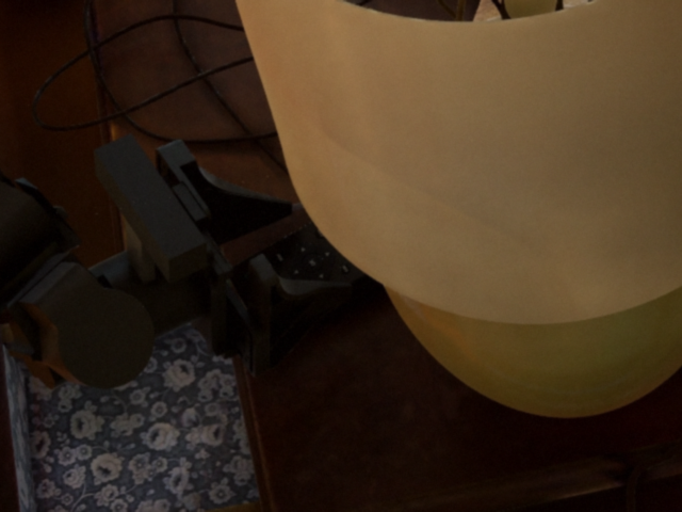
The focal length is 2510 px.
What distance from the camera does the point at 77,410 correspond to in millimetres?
1724

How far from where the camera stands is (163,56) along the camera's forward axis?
1.88 meters

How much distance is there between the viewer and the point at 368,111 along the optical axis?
1.14 metres

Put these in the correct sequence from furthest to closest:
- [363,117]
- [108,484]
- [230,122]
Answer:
1. [230,122]
2. [108,484]
3. [363,117]

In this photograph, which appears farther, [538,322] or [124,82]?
[124,82]

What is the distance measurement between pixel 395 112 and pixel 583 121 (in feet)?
0.28

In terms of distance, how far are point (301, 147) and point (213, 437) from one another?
0.49 metres

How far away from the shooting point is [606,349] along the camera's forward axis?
54.92 inches

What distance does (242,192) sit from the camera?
1.58 meters

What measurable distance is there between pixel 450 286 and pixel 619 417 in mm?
346

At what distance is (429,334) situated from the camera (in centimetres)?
143.6

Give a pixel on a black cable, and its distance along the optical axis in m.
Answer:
(42, 90), 1.849 m

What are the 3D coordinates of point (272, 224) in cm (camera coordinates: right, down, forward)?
(-4.6, -2.1, 167.0)

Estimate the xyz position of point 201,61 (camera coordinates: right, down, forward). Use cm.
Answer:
(-10.4, -14.6, 187.8)

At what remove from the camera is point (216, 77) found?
187.1 centimetres

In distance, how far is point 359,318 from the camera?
163.1 cm

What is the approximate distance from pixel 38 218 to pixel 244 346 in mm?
158
